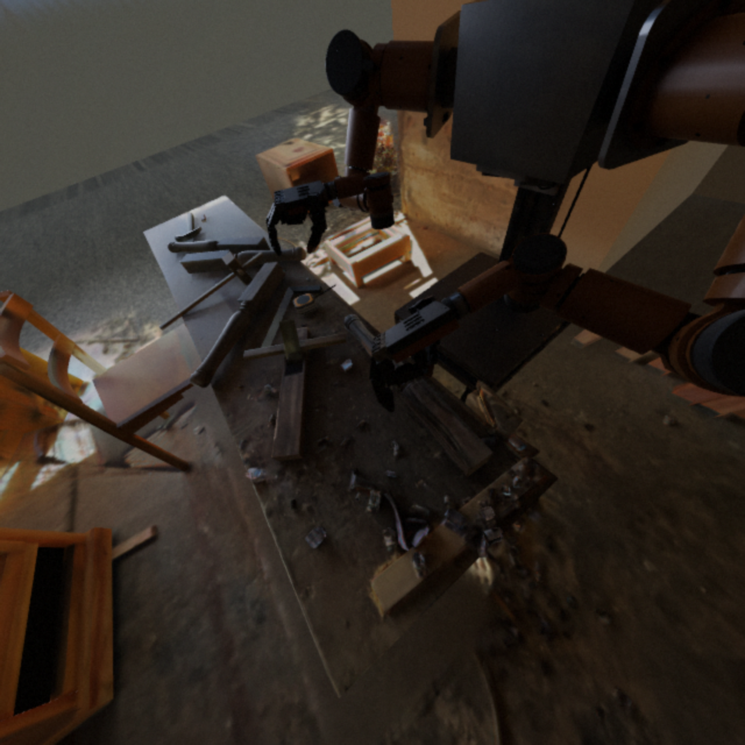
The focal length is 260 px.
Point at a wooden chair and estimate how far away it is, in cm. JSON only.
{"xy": [140, 377], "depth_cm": 115.9}
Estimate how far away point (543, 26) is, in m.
0.484
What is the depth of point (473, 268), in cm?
129.6
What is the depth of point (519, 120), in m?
0.591
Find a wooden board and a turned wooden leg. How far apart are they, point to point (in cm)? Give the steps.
Wooden board: pixel (440, 550), depth: about 44.9 cm
Turned wooden leg: pixel (460, 454), depth: about 48.6 cm
Difference across the image: about 15.8 cm
Depth difference = 48.6 - 44.9 = 3.7 cm
Distance = sqrt(difference across the image^2 + depth difference^2) = sqrt(15.8^2 + 3.7^2) = 16.2 cm
